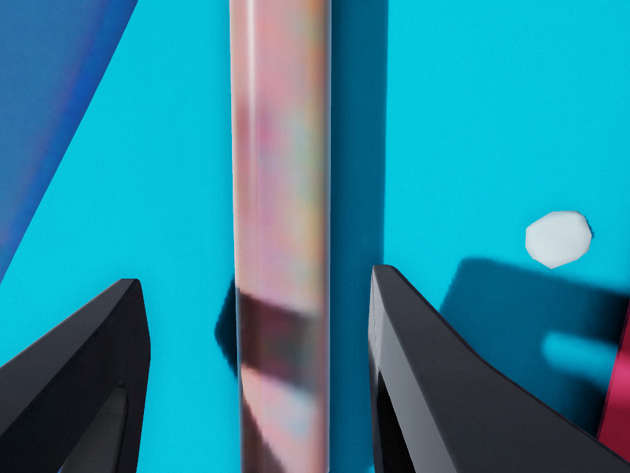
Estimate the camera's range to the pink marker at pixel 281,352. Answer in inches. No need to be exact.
about 4 inches
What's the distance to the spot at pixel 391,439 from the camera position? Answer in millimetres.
about 94 millimetres
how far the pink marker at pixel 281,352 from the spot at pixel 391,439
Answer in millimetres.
about 26 millimetres
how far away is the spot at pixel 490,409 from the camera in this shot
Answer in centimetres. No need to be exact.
about 6 centimetres
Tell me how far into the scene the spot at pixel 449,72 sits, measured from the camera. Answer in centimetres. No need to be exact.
about 12 centimetres
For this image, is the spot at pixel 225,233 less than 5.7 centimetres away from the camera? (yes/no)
no
